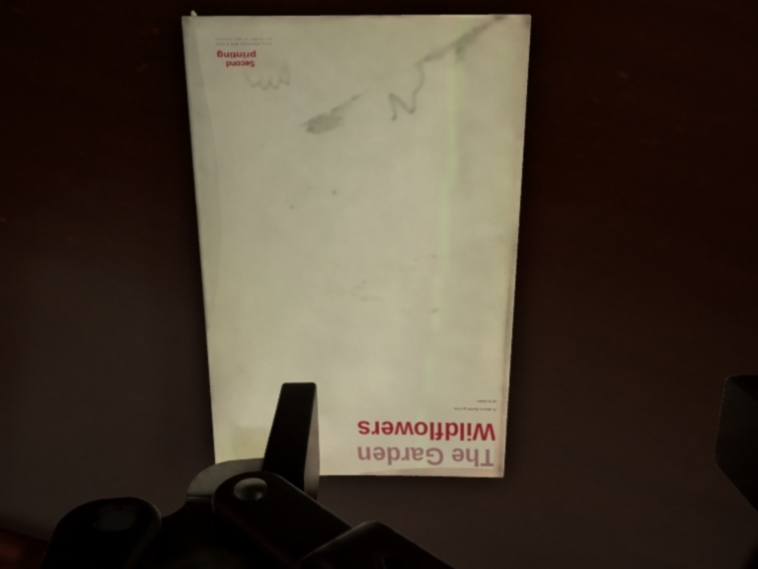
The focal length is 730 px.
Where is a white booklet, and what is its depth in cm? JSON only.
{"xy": [359, 284], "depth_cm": 28.9}
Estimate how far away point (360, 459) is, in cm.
31.4
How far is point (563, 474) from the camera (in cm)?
32.2
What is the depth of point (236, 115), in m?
0.27
